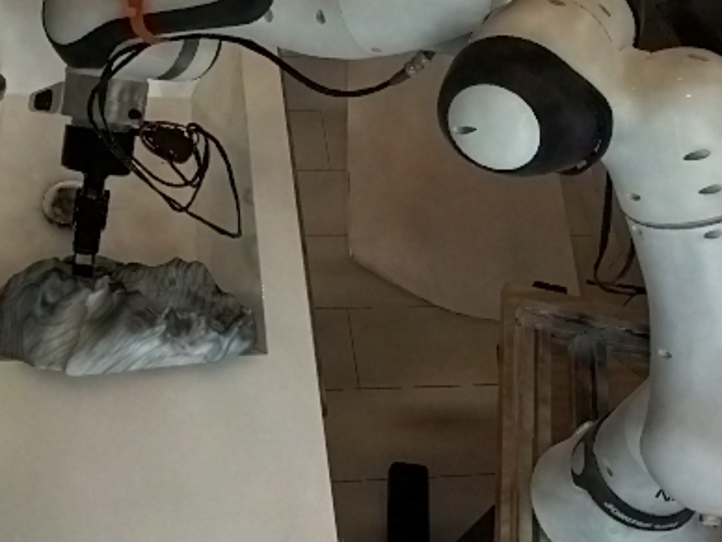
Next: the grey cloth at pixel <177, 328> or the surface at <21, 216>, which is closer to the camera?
grey cloth at pixel <177, 328>
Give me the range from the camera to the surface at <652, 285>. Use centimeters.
70.0
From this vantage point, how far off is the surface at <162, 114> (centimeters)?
121.8
